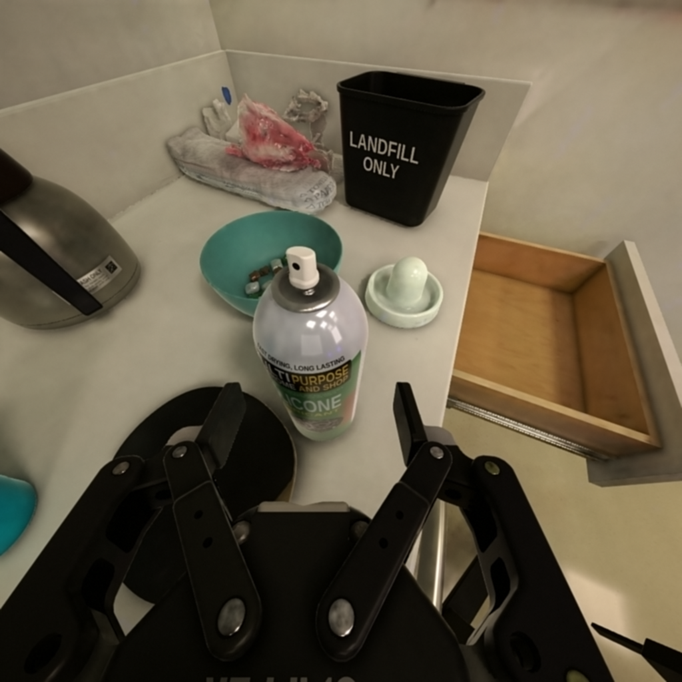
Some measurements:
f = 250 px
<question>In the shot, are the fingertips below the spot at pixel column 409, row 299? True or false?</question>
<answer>True.</answer>
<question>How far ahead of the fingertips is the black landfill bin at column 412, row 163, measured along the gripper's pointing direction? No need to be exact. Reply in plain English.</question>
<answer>Only counting the approach direction, the black landfill bin at column 412, row 163 is forward of the fingertip plane by 33 centimetres.</answer>
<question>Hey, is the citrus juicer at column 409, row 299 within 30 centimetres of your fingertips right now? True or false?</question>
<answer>True</answer>
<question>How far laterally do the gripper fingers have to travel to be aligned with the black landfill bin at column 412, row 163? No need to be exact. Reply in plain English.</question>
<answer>Laterally, the black landfill bin at column 412, row 163 lies away from the gripper tips by 12 centimetres right.</answer>
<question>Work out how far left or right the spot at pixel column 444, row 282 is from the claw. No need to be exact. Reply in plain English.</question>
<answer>The side offset from the fingertips to the spot at pixel column 444, row 282 works out to 17 centimetres right.</answer>
